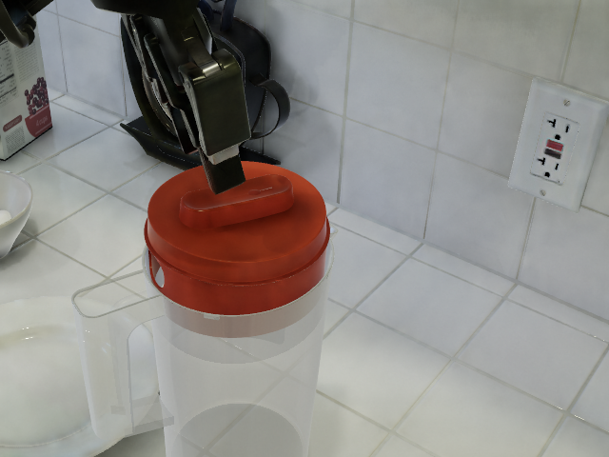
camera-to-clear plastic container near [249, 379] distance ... 59.0 cm
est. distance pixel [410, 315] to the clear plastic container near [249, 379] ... 31.5 cm
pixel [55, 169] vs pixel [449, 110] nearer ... Pixel [449, 110]
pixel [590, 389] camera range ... 79.9 cm
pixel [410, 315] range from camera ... 87.2 cm
